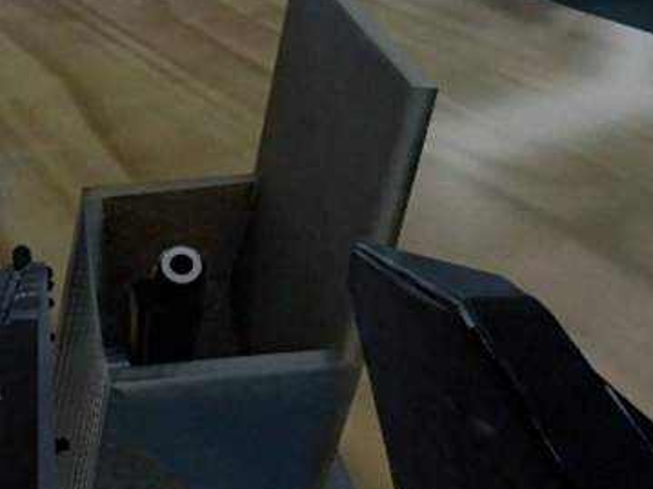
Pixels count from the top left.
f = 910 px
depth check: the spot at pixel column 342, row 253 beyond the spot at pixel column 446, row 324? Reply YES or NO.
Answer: YES
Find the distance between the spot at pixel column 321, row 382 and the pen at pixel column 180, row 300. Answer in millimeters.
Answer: I'd say 42 mm.
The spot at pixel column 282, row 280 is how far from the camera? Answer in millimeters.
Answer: Roughly 227 mm.
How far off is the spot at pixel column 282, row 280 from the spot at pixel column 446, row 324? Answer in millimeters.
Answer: That's roughly 151 mm.
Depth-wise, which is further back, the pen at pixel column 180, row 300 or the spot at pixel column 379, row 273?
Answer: The pen at pixel column 180, row 300 is more distant.
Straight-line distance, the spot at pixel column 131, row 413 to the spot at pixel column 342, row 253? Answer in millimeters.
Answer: ~54 mm
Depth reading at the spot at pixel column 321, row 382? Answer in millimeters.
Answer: Close to 192 mm.
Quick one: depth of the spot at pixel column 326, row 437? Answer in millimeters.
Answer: It's roughly 200 mm from the lens.
